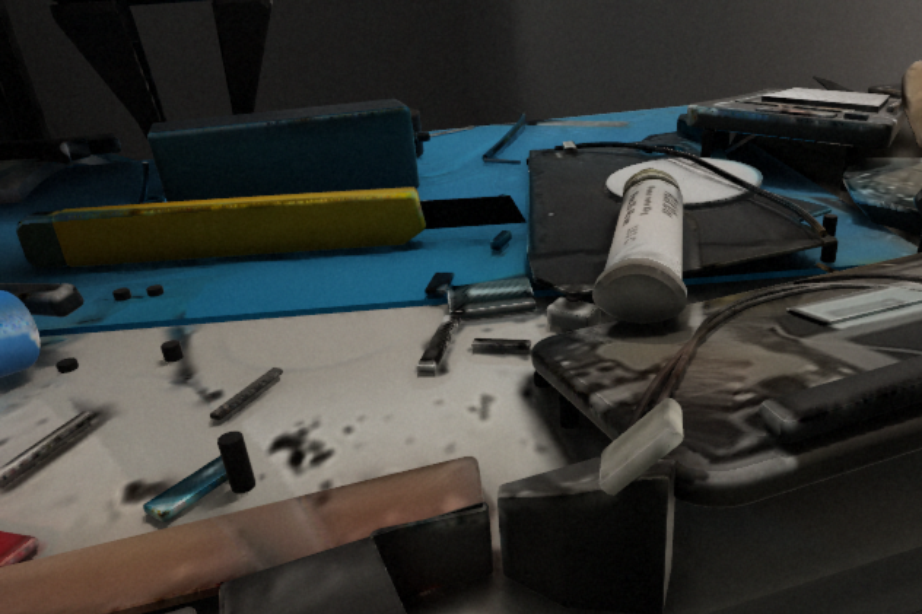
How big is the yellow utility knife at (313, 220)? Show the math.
Actual span ≈ 15.6 cm
Opposite edges: (19, 241), (517, 207)
Span in pixels = √((517 - 19)² + (241 - 207)²) = 499 px
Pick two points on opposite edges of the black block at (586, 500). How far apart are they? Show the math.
Actual span ≈ 2.6 cm
Opposite edges: (497, 492), (673, 508)
Span in pixels = √((673 - 497)² + (508 - 492)²) = 177 px
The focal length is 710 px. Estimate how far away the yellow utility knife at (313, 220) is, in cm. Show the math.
Depth = focal length × actual span / span in pixels = 710 × 15.6 / 499 = 22.2 cm
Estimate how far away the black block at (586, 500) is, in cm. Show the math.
Depth = focal length × actual span / span in pixels = 710 × 2.6 / 177 = 10.4 cm
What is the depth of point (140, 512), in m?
0.13
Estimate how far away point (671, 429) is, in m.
0.09
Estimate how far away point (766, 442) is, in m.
0.10
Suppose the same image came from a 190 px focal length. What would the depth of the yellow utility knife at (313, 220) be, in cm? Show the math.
Depth = focal length × actual span / span in pixels = 190 × 15.6 / 499 = 5.9 cm
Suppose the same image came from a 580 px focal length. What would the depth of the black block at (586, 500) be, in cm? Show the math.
Depth = focal length × actual span / span in pixels = 580 × 2.6 / 177 = 8.5 cm
